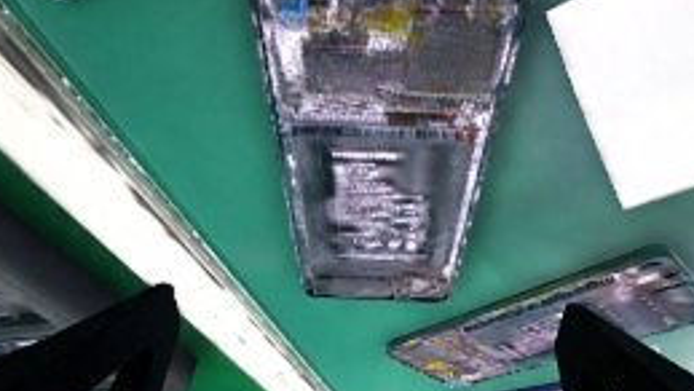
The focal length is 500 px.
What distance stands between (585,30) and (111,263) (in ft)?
0.839

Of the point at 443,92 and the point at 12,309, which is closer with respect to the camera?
the point at 443,92

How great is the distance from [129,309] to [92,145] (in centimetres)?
11.2

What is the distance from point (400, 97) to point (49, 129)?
126 mm

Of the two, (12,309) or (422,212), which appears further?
(12,309)

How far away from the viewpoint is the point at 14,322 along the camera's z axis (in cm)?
27.5

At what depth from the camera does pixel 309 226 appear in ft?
0.673

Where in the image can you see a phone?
(344, 84)

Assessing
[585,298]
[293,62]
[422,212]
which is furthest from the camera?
[585,298]

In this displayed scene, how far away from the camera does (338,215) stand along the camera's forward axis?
198mm

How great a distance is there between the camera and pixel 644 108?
15.5 centimetres

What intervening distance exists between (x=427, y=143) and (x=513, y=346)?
16.6cm

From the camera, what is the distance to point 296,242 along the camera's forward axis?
215mm

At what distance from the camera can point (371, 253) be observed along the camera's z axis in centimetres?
21.6

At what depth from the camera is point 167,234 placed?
0.227m

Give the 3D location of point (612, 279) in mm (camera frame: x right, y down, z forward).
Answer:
(122, 38, 221)

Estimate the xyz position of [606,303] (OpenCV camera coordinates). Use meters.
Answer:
(0.127, 0.052, 0.235)

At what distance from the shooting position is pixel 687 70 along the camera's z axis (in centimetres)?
14.4
